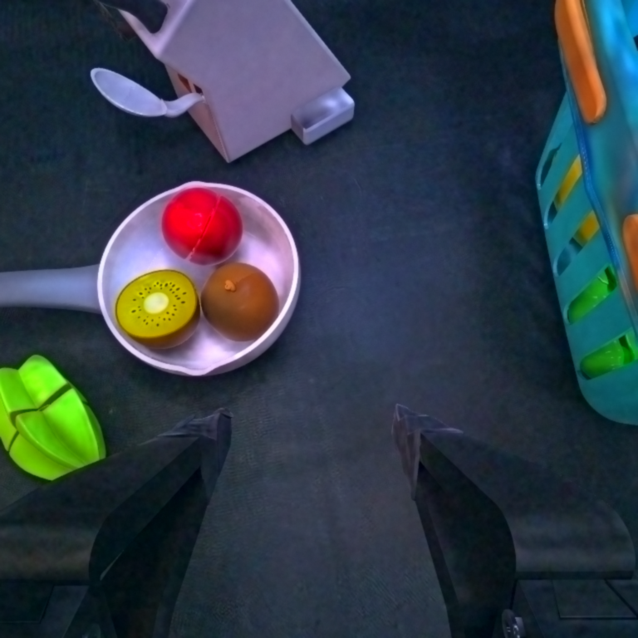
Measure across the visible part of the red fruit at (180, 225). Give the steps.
Real size ≈ 4.0 cm
Edges: (170, 248), (200, 187)
Apparent size = √((200 - 170)² + (248 - 187)²) = 68 px
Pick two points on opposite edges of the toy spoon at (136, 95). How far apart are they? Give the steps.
Real size ≈ 5.2 cm
Edges: (95, 85), (188, 109)
Apparent size = √((188 - 95)² + (109 - 85)²) = 96 px
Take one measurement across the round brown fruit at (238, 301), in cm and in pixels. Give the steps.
Real size ≈ 4.4 cm
Edges: (213, 328), (266, 274)
Apparent size = √((266 - 213)² + (328 - 274)²) = 76 px
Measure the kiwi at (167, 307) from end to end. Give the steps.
Real size ≈ 4.5 cm
Edges: (118, 323), (198, 297)
Apparent size = √((198 - 118)² + (323 - 297)²) = 84 px
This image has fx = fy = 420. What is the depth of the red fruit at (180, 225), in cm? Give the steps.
Distance from the camera = focal length × real size / apparent size = 420 × 4.0 / 68 = 24.7 cm
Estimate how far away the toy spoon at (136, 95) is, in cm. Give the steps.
Distance from the camera = focal length × real size / apparent size = 420 × 5.2 / 96 = 22.8 cm
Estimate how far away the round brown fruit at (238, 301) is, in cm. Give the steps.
Distance from the camera = focal length × real size / apparent size = 420 × 4.4 / 76 = 24.3 cm
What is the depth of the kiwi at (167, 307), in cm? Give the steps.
Distance from the camera = focal length × real size / apparent size = 420 × 4.5 / 84 = 22.5 cm
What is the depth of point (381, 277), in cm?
28.0
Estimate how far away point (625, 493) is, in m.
0.24
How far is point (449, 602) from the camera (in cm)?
10.1
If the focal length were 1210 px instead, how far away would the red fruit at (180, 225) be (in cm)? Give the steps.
Distance from the camera = focal length × real size / apparent size = 1210 × 4.0 / 68 = 71.2 cm
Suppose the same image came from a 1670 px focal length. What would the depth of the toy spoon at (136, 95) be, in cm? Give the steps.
Distance from the camera = focal length × real size / apparent size = 1670 × 5.2 / 96 = 90.5 cm
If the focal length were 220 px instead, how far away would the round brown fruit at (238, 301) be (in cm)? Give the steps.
Distance from the camera = focal length × real size / apparent size = 220 × 4.4 / 76 = 12.7 cm
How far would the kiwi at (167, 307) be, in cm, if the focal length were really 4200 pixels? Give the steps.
Distance from the camera = focal length × real size / apparent size = 4200 × 4.5 / 84 = 225.0 cm
